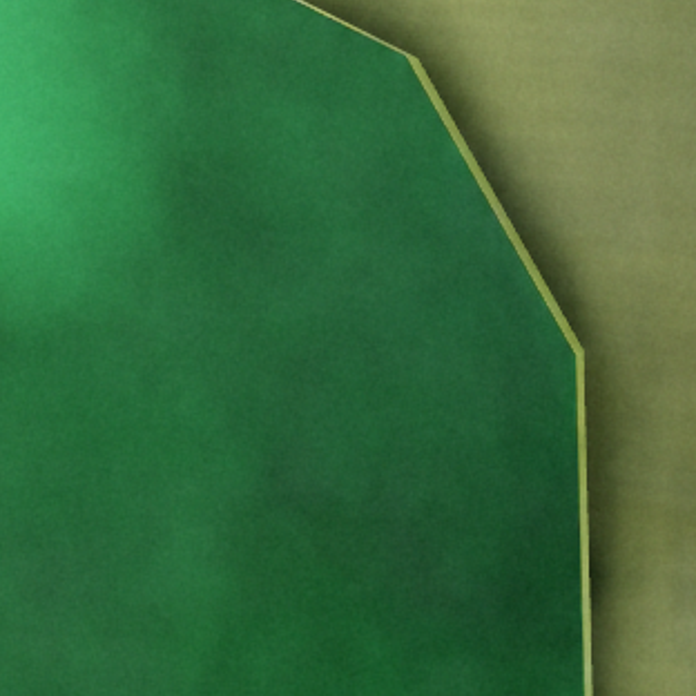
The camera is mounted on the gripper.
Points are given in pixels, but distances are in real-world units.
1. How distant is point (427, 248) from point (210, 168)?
About 1.8 centimetres.
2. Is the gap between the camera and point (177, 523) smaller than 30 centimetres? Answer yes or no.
Yes.
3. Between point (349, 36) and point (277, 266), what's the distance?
About 1.8 centimetres.
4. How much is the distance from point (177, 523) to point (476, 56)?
About 4.2 centimetres.
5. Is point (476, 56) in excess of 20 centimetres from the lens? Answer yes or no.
No.
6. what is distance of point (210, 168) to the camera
About 11.5 centimetres.
